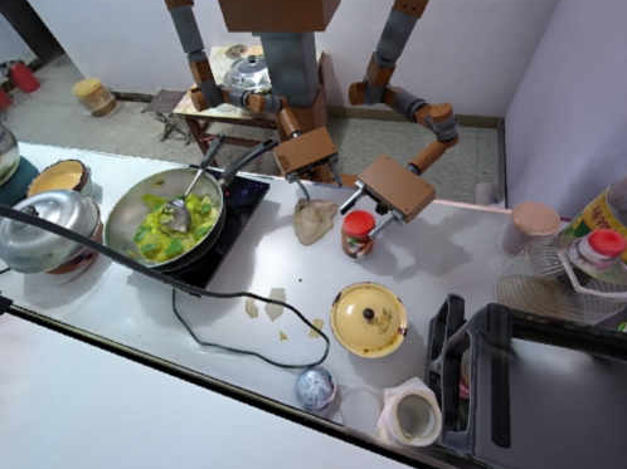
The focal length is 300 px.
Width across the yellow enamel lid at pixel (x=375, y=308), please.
15.6 centimeters wide.

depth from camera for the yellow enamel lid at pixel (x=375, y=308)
It's 61.6 centimeters away.

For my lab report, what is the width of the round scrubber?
My estimate is 8.2 centimeters.

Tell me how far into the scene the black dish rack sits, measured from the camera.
The camera is 27.2 centimeters from the black dish rack.

